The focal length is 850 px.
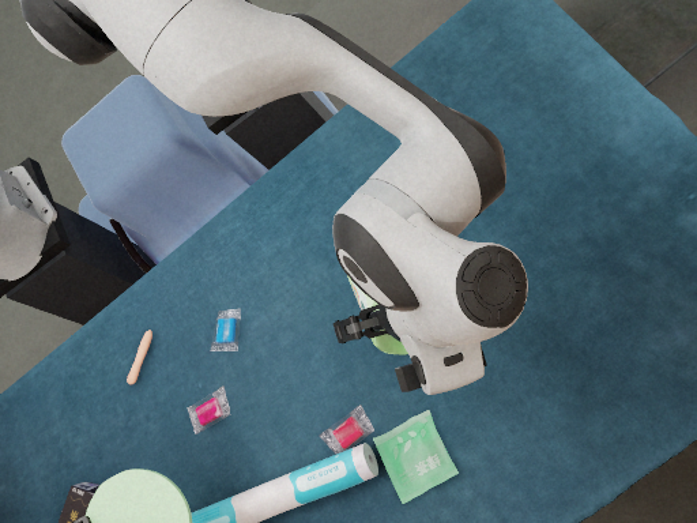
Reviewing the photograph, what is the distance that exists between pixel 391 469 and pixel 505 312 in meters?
0.50

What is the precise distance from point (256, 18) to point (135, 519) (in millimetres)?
640

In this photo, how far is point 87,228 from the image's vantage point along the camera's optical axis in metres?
1.64

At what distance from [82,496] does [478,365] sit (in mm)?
738

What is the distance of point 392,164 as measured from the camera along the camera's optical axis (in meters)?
0.76

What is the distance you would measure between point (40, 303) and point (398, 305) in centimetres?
103.3

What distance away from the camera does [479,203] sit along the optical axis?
766 millimetres

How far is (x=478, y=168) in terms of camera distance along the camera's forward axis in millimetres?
749

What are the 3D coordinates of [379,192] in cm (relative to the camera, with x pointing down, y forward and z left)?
(-6.0, 73.8, -2.7)

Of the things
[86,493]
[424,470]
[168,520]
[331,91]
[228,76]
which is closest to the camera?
[228,76]

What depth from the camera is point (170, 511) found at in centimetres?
103.9

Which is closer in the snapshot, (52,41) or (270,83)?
(270,83)

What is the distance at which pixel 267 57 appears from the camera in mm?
736

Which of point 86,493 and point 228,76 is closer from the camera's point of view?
point 228,76

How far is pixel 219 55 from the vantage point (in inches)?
28.41

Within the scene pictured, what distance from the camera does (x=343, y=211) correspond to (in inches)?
29.33

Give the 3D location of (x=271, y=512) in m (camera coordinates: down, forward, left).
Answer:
(0.344, 1.157, 0.105)
